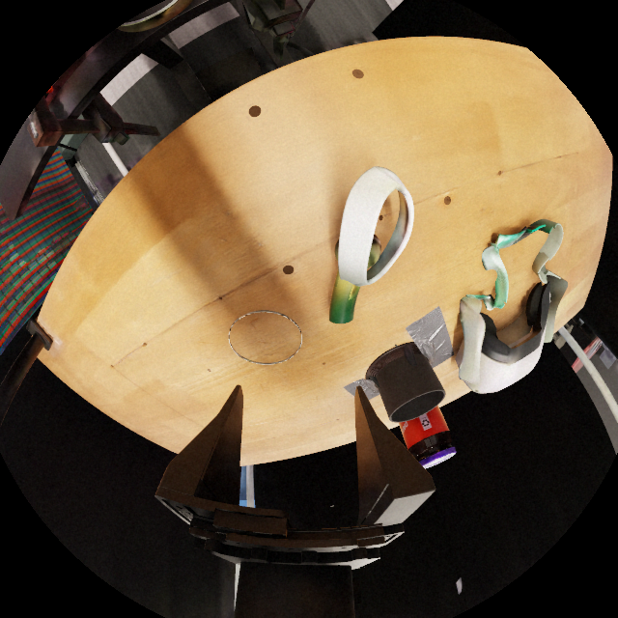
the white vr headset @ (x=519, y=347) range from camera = 8.6 inches
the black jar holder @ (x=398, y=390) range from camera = 9.9 inches
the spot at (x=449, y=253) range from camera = 8.0 inches
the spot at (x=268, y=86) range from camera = 4.2 inches
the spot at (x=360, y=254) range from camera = 5.9 inches
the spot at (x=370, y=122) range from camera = 5.1 inches
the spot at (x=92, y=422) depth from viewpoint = 14.0 inches
